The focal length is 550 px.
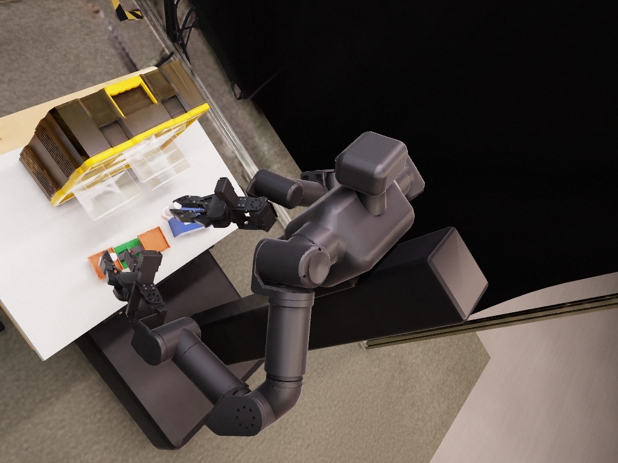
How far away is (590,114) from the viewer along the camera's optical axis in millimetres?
1944

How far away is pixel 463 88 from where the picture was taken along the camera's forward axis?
2.173 metres

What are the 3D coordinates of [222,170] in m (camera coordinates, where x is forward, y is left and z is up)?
(1.838, 0.290, 0.207)

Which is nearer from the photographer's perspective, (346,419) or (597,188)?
(597,188)

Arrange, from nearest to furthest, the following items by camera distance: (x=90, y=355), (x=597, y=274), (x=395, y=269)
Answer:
(x=395, y=269)
(x=90, y=355)
(x=597, y=274)

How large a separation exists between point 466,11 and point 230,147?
1240 millimetres

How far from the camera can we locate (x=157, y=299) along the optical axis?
4.005 feet

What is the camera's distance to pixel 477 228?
2.436m

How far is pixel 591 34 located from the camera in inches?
71.47

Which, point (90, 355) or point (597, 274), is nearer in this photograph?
point (90, 355)

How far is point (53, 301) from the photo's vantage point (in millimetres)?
1386

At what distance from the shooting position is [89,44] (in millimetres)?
2346

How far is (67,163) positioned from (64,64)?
1.224 m

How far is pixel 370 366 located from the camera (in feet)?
9.377

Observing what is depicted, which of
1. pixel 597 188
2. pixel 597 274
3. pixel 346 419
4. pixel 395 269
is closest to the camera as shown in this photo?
pixel 395 269

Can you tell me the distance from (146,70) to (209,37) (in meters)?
1.055

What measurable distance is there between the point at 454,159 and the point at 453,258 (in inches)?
51.19

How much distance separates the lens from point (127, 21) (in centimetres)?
250.1

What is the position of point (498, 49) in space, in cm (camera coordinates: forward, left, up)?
(200.7, -69.9, 67.0)

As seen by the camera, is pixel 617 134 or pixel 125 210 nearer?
pixel 125 210

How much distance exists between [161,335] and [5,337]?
100.8 centimetres

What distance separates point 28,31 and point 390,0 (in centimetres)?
144.9

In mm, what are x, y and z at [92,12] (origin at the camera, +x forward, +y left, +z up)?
(2396, 954, 962)
